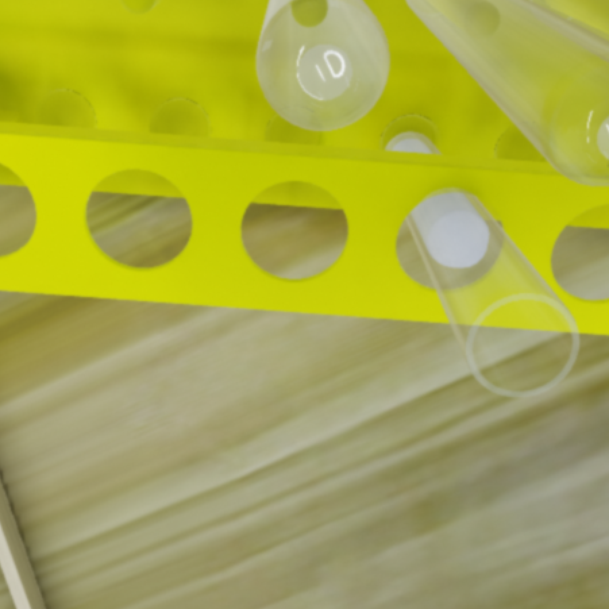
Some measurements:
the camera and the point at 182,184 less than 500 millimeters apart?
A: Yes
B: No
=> A
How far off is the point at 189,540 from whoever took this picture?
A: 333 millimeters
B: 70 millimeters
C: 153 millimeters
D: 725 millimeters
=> A
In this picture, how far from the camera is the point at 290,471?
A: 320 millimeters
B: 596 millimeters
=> A
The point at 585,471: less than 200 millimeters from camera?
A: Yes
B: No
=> B
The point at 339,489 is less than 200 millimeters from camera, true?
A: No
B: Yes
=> A
